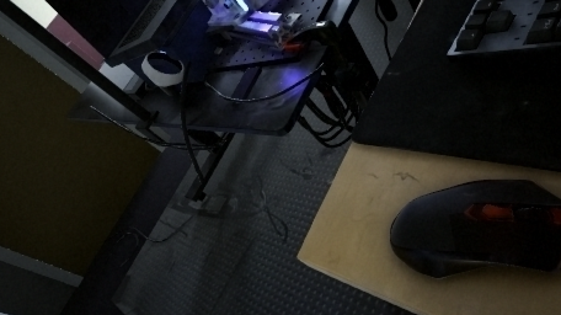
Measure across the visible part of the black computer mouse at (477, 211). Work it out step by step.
Actual span: about 6.2 cm
Opposite edges: (476, 181), (479, 267)
Span in the image = sqrt((479 - 476)^2 + (267 - 181)^2) = 86 px
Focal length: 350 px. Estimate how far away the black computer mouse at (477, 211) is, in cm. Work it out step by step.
Distance from the camera = focal length * actual span / span in the image = 350 * 6.2 / 86 = 25.2 cm
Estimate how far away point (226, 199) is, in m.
1.707
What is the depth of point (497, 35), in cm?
32.2
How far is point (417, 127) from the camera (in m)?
0.347
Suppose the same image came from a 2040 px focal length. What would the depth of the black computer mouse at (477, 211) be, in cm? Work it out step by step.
Distance from the camera = focal length * actual span / span in the image = 2040 * 6.2 / 86 = 147.1 cm
